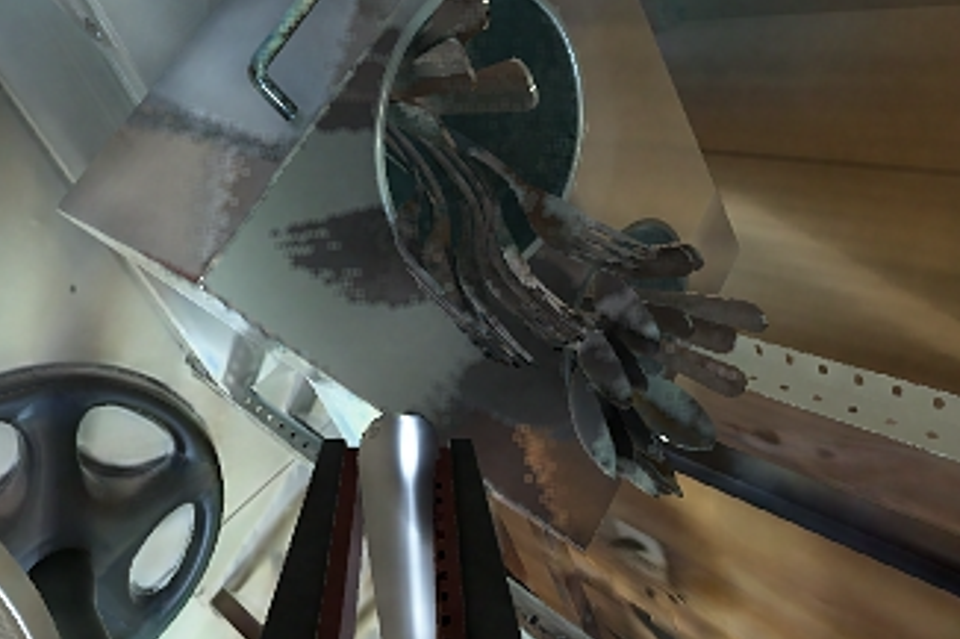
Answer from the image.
Relative to the end effector, the utensils at (546,328) falls on the right.
The camera sees the utensils at (546,328) at a depth of 27.3 centimeters.
